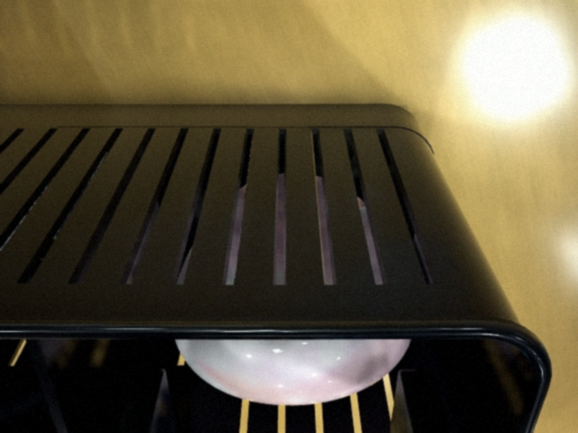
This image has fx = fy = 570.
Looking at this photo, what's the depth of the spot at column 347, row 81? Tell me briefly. The spot at column 347, row 81 is at a depth of 7.4 inches.
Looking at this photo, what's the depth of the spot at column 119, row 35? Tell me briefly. The spot at column 119, row 35 is at a depth of 7.1 inches.
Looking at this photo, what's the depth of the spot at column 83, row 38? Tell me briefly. The spot at column 83, row 38 is at a depth of 7.1 inches.
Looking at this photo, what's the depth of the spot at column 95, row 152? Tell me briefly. The spot at column 95, row 152 is at a depth of 6.3 inches.
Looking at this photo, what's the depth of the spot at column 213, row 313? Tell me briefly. The spot at column 213, row 313 is at a depth of 4.1 inches.
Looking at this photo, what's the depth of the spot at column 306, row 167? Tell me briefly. The spot at column 306, row 167 is at a depth of 6.0 inches.
